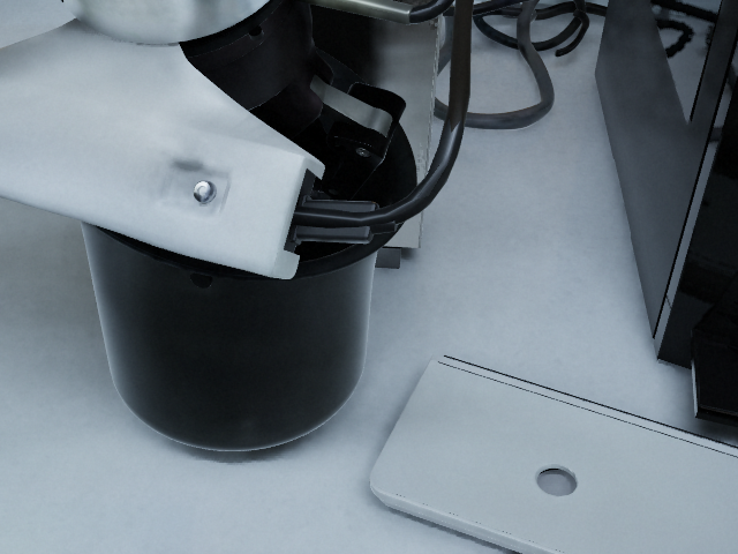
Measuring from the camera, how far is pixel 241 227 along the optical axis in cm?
34.3

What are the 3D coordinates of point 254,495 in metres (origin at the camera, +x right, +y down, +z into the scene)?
(-0.056, 0.107, 0.583)

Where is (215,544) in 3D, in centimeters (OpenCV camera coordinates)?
(-7.3, 12.6, 56.1)

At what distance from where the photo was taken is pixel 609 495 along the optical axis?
0.560m

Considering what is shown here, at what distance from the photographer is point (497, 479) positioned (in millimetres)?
565

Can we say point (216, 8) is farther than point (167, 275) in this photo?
No

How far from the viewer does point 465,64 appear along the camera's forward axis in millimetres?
344

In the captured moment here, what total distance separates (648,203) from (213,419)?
301 millimetres

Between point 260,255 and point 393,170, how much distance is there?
0.697 ft

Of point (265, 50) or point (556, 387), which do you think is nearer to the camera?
point (265, 50)

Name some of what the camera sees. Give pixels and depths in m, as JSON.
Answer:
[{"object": "light grey slab", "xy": [399, 501], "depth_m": 0.555}, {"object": "power cables", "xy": [511, 43], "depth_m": 0.917}, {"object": "grey rectangular slab", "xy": [476, 435], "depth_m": 0.586}]

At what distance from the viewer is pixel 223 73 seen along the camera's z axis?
0.396 metres

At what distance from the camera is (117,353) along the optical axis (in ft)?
1.825

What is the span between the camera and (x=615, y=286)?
0.715 meters

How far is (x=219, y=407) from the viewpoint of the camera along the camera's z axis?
54.4cm

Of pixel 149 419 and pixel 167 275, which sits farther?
pixel 149 419

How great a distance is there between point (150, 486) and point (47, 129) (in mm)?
268

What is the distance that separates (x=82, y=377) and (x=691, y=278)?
0.327 meters
